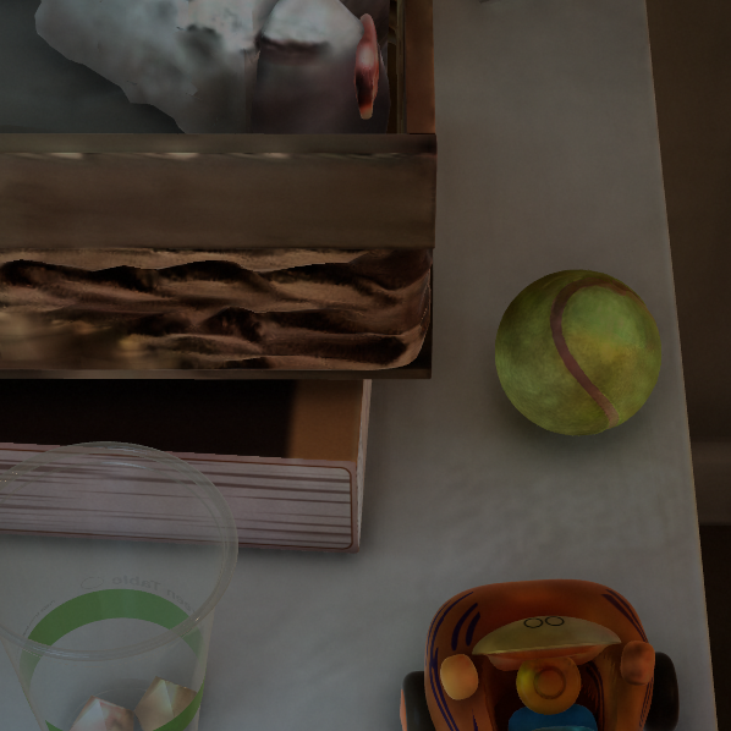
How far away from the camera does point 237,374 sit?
3.632 ft

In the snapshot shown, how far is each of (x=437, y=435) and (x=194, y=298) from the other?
14.4cm

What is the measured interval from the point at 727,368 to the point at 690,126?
0.878 feet

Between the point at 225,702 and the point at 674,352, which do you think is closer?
the point at 225,702

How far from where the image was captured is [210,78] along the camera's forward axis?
1041 millimetres

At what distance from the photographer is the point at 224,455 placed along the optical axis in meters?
1.100

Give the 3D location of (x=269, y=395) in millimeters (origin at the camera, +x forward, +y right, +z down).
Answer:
(1120, -35, 11)

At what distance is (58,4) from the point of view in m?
1.053

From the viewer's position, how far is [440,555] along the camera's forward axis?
3.728ft

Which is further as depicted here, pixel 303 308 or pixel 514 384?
pixel 514 384

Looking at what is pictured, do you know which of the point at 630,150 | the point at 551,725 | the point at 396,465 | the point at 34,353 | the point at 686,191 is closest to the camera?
the point at 551,725

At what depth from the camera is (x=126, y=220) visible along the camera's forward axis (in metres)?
1.043

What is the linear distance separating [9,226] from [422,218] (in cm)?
14.2

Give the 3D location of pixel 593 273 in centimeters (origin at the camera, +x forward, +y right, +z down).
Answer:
(115.4, 8.6, -3.5)

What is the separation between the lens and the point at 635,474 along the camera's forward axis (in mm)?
1163

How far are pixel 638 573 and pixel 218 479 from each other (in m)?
0.160

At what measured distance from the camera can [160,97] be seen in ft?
3.469
